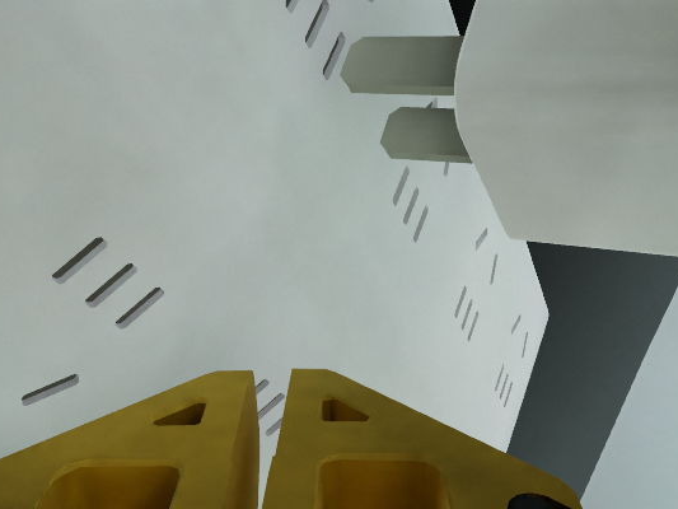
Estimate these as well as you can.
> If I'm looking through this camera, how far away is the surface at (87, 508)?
0.081 meters
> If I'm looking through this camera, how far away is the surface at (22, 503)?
0.072 meters
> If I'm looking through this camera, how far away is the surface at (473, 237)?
0.180 meters
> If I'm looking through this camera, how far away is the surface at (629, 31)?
0.073 meters
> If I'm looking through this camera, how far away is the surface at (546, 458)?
0.428 meters
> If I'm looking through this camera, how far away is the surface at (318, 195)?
0.120 meters
